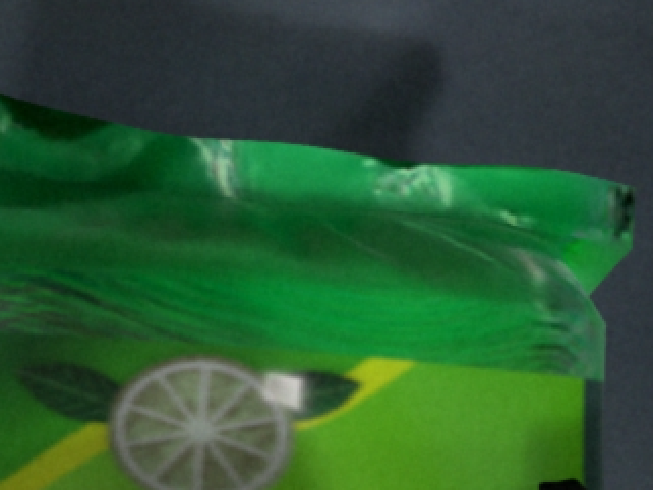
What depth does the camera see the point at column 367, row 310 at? Approximately 11.2 centimeters.
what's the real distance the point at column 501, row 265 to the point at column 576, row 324 Approximately 1.3 centimeters.
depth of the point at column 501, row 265 Approximately 12.3 centimeters.
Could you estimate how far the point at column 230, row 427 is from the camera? Approximately 10.8 centimeters.
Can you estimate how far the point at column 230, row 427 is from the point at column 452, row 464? Approximately 3.0 centimeters.
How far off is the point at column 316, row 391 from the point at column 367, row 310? Approximately 1.3 centimeters.
